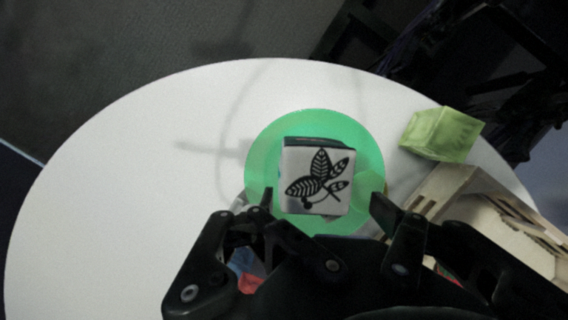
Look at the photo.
What depth does the camera see the light green block at (424, 127) at?
226 mm

Pick the nearer of point (478, 84) and point (288, 224).
point (288, 224)

Tell me how far into the scene point (239, 258) sits, measured from the camera.
250 mm

What's the range from the camera to point (191, 115)?
265 mm

depth of point (239, 115)
264 mm

If you measured from the camera, would point (508, 46) or point (522, 292) be closer?
point (522, 292)

Between the light green block at (424, 127) and point (522, 292), how far is it?
212 mm

